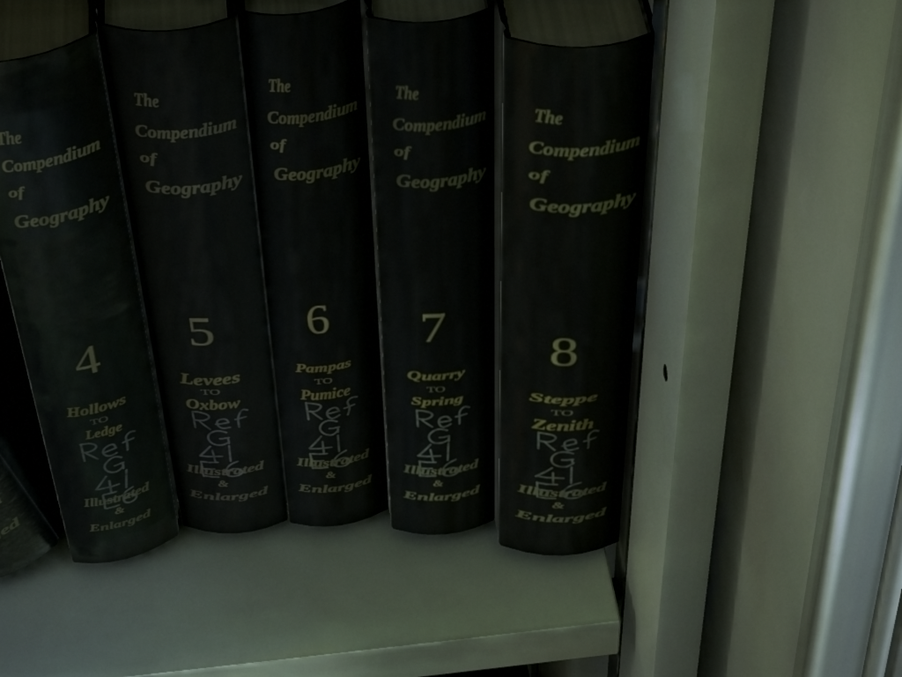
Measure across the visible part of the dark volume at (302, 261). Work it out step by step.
Physical span ≈ 4.6 cm
Edges: (263, 264), (375, 257)
Span in the image = √((375 - 263)² + (264 - 257)²) = 112 px
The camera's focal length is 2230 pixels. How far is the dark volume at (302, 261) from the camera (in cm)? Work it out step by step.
Distance from the camera = focal length · physical span / span in the image = 2230 · 4.6 / 112 = 91.6 cm
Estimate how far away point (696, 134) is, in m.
0.749
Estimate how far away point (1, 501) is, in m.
0.969
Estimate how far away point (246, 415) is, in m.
0.962
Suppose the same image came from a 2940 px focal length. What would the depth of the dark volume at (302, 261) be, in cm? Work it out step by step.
Distance from the camera = focal length · physical span / span in the image = 2940 · 4.6 / 112 = 120.7 cm
